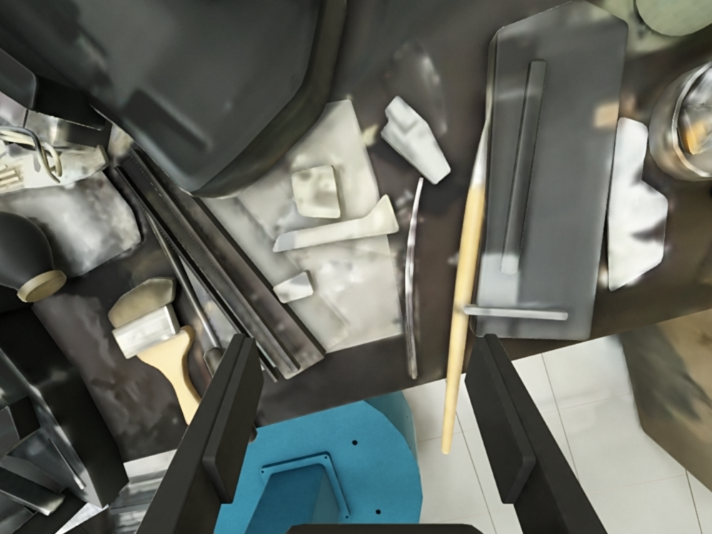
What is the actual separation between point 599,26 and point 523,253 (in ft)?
0.556

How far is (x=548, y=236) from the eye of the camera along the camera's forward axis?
28.3 cm

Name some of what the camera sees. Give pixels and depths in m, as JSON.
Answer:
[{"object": "white flat irregular scrap", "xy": [632, 213], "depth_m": 0.287}, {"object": "black rubber bulb blower", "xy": [23, 247], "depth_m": 0.303}, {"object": "long wooden stick", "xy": [453, 362], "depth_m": 0.317}, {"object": "dark grey rail strip", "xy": [270, 312], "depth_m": 0.324}]

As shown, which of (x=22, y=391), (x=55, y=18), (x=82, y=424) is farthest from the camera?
(x=82, y=424)

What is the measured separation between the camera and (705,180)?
11.28 inches

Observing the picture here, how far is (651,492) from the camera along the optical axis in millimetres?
1079

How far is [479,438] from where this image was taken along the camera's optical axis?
1.107 metres

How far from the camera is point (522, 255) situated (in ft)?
0.943

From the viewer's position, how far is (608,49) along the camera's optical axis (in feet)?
0.849

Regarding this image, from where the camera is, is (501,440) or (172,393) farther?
(172,393)

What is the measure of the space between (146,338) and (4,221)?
149 mm

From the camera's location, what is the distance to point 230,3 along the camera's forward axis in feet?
0.769

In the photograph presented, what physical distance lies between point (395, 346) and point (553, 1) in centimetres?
30.7

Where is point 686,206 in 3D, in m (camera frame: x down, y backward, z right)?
(-0.049, -0.291, 0.268)

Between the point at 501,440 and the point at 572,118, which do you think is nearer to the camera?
the point at 501,440

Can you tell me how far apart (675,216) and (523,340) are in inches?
6.17

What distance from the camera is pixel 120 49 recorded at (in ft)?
0.805

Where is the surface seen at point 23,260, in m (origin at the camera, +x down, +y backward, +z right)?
(-0.006, -0.302, -0.282)
